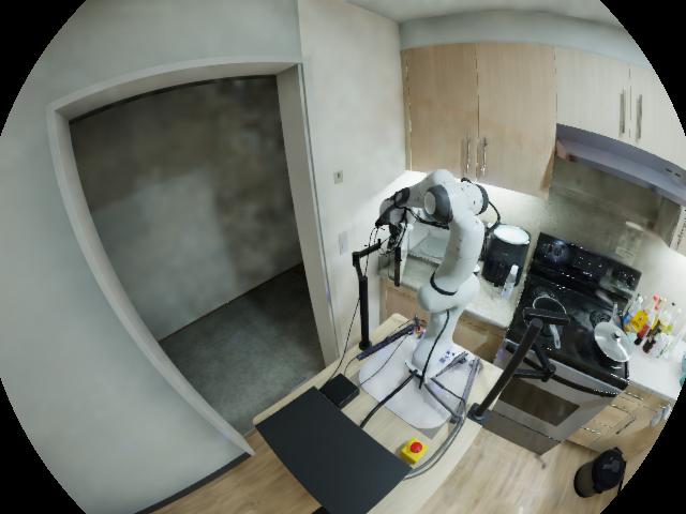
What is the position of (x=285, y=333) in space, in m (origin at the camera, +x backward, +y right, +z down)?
(-2.303, -0.554, 0.741)

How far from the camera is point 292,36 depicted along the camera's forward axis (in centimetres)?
67.5

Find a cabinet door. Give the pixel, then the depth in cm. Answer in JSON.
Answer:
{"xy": [517, 145], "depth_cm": 92.1}

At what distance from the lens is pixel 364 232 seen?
136.6 cm

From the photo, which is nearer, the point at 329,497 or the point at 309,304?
the point at 329,497

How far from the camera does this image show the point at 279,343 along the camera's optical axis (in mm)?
2198

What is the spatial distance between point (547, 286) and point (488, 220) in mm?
594

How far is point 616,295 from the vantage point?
2.719ft

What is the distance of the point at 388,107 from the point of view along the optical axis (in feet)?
3.859

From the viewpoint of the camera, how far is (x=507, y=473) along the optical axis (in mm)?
927

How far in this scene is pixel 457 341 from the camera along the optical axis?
135.9 cm

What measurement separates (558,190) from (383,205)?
109.5 centimetres

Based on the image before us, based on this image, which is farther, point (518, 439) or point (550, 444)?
point (518, 439)

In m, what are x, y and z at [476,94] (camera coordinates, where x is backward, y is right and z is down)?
(-0.943, 0.666, -0.811)

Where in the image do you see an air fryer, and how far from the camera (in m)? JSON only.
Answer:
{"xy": [506, 252], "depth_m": 1.204}

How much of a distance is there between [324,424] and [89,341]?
864 mm

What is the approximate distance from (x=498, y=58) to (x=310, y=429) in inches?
69.02

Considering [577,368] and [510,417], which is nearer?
[577,368]

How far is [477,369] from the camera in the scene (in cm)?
91.7
